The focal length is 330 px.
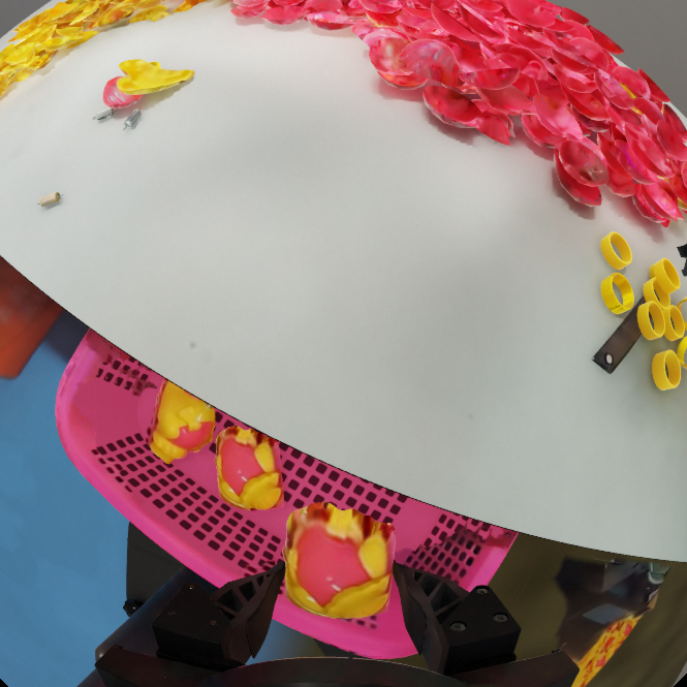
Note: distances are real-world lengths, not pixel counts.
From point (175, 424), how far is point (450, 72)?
0.342m

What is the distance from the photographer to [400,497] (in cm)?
28.1

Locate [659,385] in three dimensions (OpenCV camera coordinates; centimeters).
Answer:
(20.7, 3.0, 14.9)

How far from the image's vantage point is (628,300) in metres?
0.158

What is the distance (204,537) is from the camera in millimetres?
204

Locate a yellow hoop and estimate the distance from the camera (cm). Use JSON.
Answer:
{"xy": [643, 314], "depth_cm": 15.4}

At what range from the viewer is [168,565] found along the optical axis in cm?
64.3

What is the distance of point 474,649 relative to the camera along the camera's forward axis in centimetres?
6.8

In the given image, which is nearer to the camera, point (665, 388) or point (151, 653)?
point (665, 388)

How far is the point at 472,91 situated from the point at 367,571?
31.6cm

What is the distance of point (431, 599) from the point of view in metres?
0.105

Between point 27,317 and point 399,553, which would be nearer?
point 399,553

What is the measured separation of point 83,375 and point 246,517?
18.4cm

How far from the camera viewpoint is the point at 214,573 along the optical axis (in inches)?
7.12

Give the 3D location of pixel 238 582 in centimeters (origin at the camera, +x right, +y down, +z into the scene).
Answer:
(-5.0, 11.5, 12.7)

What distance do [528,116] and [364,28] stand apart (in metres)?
0.167

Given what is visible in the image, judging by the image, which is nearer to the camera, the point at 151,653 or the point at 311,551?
the point at 311,551

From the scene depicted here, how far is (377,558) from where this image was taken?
0.468 feet
